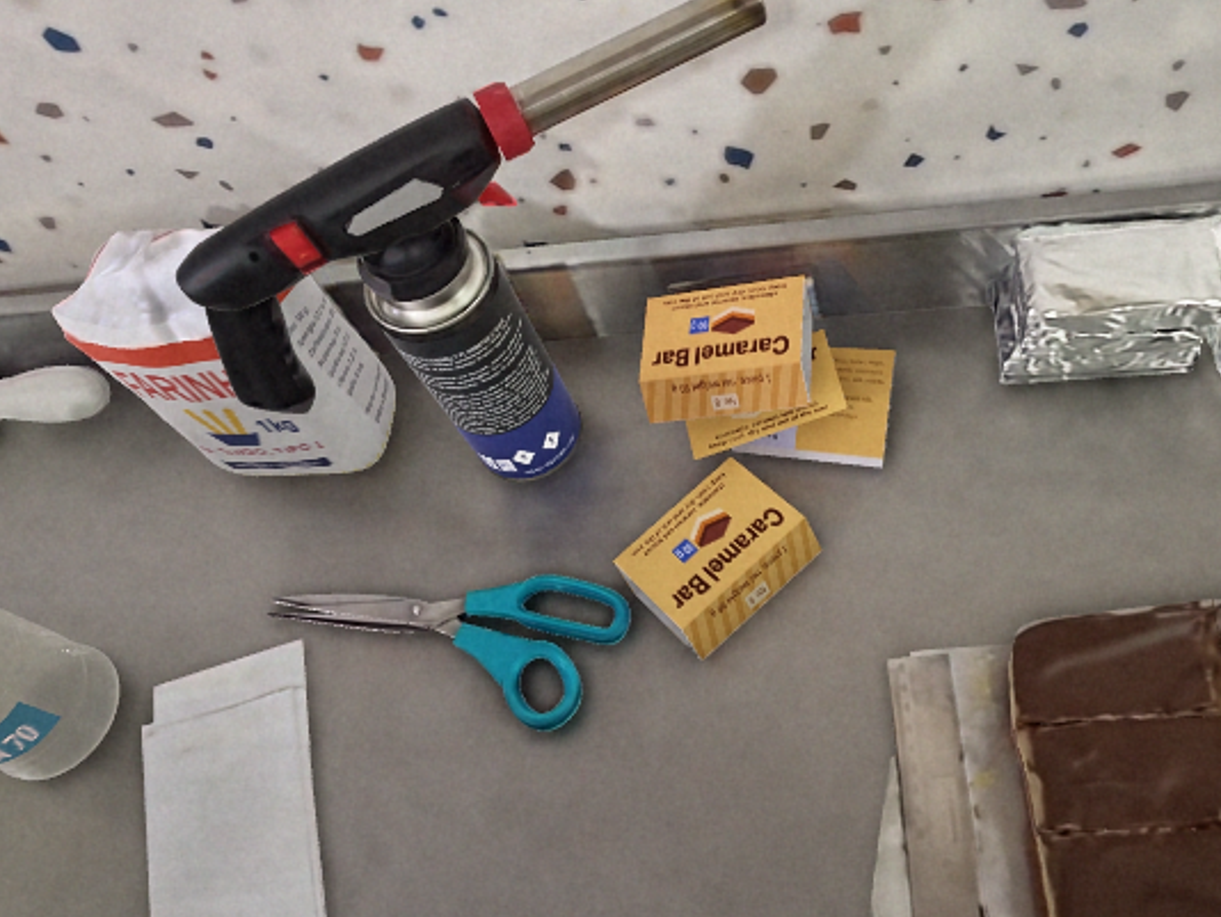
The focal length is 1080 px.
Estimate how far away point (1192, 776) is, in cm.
51.0
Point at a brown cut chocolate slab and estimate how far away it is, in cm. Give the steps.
Pixel: (1187, 671)
Endpoints: (1113, 610), (1121, 719)
Size in pixels = √((1121 − 1113)² + (719 − 610)²) = 109 px
True size ≈ 5.5 cm
Depth = focal length × true size ÷ size in pixels = 1080 × 5.5 ÷ 109 = 54.5 cm
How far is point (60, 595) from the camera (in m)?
0.69
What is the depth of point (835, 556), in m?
0.62
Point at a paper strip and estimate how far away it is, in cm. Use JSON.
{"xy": [236, 835], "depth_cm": 59.2}
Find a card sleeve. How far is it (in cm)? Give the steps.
Pixel: (753, 348)
Endpoints: (640, 359), (811, 340)
Size in pixels = √((811 − 640)² + (359 − 340)²) = 172 px
True size ≈ 9.7 cm
Depth = focal length × true size ÷ size in pixels = 1080 × 9.7 ÷ 172 = 60.9 cm
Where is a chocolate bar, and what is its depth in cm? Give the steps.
Pixel: (1089, 794)
Endpoints: (1138, 718), (1142, 829)
Size in pixels = √((1142 − 1138)² + (829 − 718)²) = 111 px
True size ≈ 5.2 cm
Depth = focal length × true size ÷ size in pixels = 1080 × 5.2 ÷ 111 = 50.6 cm
